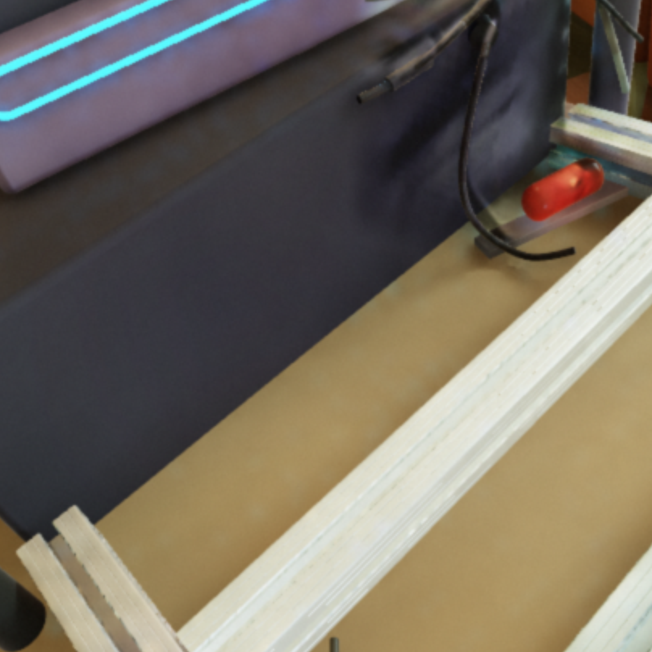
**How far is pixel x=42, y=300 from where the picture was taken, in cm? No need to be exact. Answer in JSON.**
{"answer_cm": 33}

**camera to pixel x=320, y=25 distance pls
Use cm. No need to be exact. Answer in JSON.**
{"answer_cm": 43}

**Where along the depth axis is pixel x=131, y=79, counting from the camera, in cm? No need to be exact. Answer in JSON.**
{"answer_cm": 39}

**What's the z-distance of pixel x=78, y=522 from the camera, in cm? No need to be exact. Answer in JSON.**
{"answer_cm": 38}

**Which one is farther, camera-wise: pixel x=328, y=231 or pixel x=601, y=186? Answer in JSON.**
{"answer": "pixel x=601, y=186"}

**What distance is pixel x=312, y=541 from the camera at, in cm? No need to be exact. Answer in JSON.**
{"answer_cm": 35}

